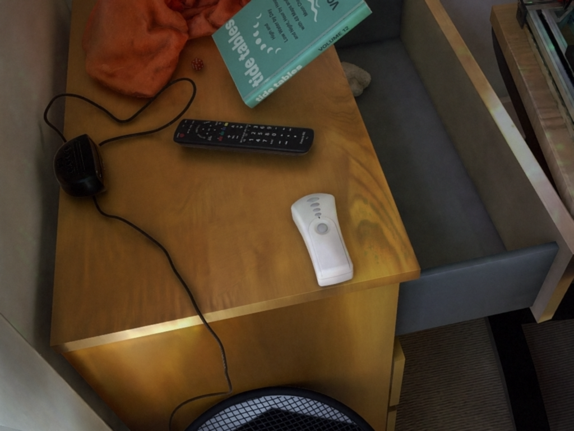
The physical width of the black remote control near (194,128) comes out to 2 in.
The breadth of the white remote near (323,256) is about 2 in.
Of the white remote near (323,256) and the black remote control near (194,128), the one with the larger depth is the black remote control.
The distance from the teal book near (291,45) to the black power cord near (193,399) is 22 in.
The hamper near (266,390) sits 38 in from the camera.
